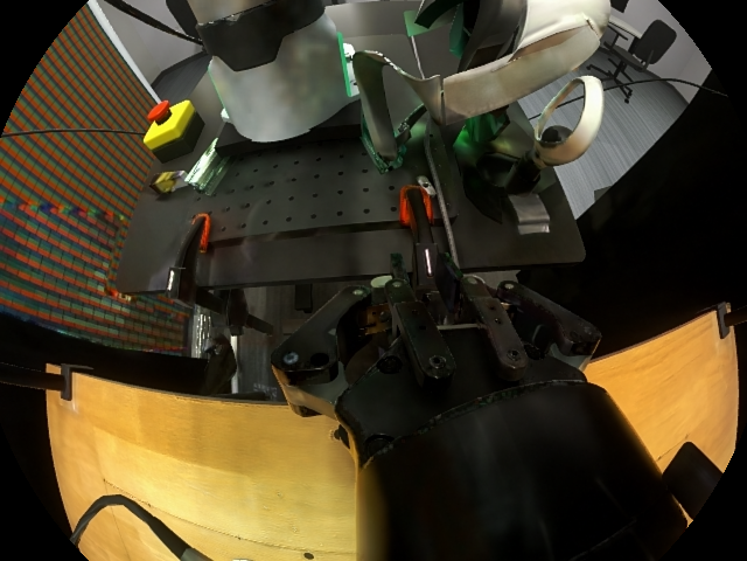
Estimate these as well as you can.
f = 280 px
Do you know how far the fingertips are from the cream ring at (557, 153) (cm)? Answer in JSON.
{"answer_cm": 15.0}
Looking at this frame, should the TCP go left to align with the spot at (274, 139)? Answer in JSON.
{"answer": true}
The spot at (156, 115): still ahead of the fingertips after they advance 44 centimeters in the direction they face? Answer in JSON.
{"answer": false}
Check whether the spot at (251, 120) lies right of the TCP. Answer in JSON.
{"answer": false}
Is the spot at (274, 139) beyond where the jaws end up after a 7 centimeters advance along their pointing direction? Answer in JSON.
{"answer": true}
